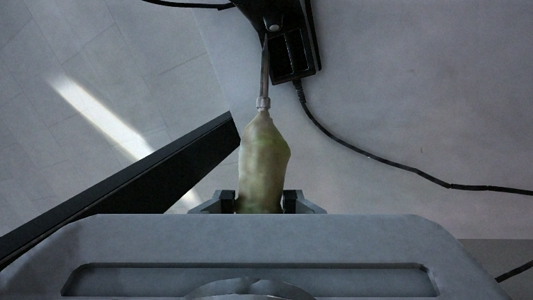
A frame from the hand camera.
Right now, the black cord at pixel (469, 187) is 22 cm from the gripper tips.
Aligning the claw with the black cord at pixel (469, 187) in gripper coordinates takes 21 cm to the right and 2 cm down.
